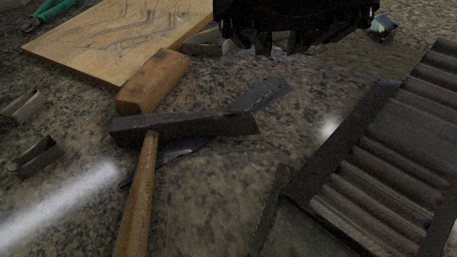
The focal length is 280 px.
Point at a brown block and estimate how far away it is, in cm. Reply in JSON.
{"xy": [154, 90], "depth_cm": 36.6}
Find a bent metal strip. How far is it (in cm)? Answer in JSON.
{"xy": [30, 162], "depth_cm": 31.4}
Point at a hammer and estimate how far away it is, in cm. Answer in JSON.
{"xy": [134, 243], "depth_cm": 23.1}
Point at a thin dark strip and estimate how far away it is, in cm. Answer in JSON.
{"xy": [254, 246], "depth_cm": 24.1}
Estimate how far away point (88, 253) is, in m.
0.26
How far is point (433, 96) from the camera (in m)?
0.24
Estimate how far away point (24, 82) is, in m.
0.46
